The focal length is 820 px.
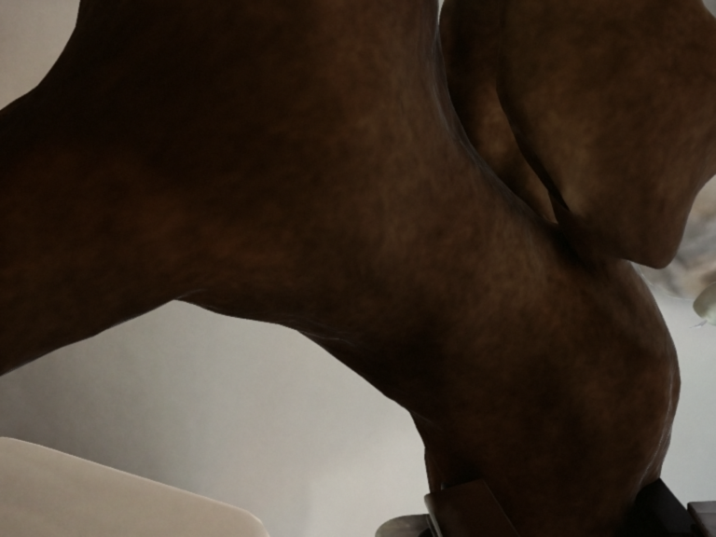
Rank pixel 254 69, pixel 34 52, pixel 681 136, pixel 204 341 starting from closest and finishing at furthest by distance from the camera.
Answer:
1. pixel 254 69
2. pixel 681 136
3. pixel 34 52
4. pixel 204 341

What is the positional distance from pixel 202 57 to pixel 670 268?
38.6 centimetres

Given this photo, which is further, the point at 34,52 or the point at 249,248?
the point at 34,52

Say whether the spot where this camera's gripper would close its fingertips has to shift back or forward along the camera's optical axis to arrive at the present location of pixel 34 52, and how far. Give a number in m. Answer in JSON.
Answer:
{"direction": "forward", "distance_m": 0.205}

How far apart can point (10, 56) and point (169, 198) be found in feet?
1.037

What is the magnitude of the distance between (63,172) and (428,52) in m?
0.050

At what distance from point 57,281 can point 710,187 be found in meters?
0.379

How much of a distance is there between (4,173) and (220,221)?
0.027m

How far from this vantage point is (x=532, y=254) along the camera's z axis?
0.404 feet

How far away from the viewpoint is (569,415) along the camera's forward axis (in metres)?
0.126

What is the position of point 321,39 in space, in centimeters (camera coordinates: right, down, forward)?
(-0.4, -2.6, 9.5)

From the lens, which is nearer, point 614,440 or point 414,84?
point 414,84

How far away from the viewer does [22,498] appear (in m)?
0.247

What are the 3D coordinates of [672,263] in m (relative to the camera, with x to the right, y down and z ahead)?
(0.166, -0.003, 0.431)

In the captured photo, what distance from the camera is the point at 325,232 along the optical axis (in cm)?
10.0

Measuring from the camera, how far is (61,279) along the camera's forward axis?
4.02 inches

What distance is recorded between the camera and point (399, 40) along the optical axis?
0.335 feet

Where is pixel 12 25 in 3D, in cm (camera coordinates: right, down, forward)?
(-15.5, -10.9, 36.7)

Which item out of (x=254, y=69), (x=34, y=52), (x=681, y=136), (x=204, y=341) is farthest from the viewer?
(x=204, y=341)

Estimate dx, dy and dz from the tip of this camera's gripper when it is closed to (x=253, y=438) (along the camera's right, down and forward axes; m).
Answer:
(-0.089, 0.043, 0.258)

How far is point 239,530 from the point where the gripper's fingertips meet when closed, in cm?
17.5

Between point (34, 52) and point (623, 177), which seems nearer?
point (623, 177)

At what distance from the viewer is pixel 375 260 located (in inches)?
4.14

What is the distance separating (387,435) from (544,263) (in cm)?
32.4

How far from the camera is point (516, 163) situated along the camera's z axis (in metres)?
0.152

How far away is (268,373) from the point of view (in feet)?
1.374

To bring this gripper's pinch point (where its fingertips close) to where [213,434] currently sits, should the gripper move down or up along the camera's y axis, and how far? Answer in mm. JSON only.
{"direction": "down", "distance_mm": 41}
